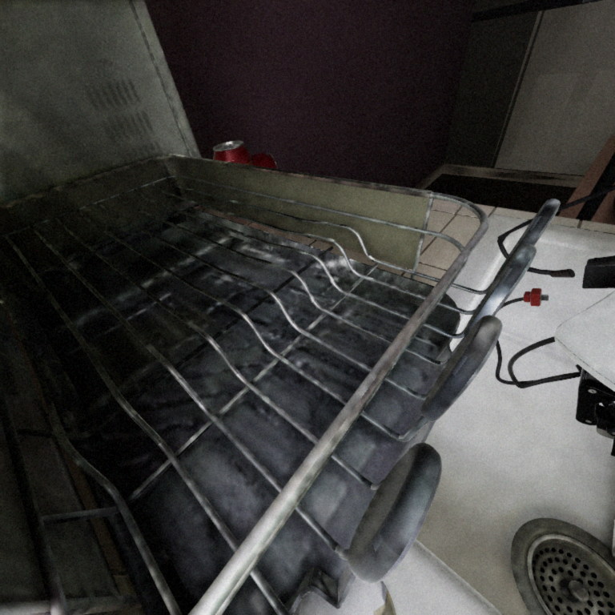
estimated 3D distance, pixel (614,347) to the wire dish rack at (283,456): 22 cm
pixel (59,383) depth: 25 cm
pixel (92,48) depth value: 37 cm
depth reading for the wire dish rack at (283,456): 19 cm
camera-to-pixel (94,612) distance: 11 cm
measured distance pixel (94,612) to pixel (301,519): 10 cm
